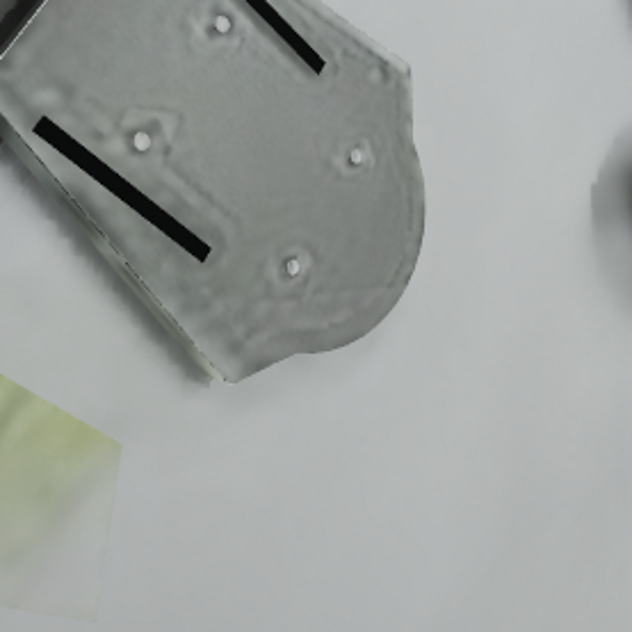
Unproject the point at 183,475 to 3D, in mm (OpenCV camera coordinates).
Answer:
(-64, 74, 382)

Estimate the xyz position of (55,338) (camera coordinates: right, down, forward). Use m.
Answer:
(-0.113, 0.009, 0.336)

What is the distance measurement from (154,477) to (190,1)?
8.61 inches

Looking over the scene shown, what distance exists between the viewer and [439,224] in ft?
1.537

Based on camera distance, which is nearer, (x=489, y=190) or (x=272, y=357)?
(x=272, y=357)

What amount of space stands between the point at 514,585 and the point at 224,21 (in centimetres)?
40.1

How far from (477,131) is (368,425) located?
0.191 metres

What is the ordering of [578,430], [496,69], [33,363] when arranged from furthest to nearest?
[578,430] → [496,69] → [33,363]

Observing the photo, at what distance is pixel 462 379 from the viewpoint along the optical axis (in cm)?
49.3

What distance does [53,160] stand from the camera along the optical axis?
304 mm

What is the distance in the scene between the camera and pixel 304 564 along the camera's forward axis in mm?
433

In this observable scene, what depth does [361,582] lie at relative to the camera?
0.459 metres

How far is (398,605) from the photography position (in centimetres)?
47.9

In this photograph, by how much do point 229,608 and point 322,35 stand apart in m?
0.287

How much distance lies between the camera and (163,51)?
32.6 cm

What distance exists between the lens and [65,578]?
35.2cm
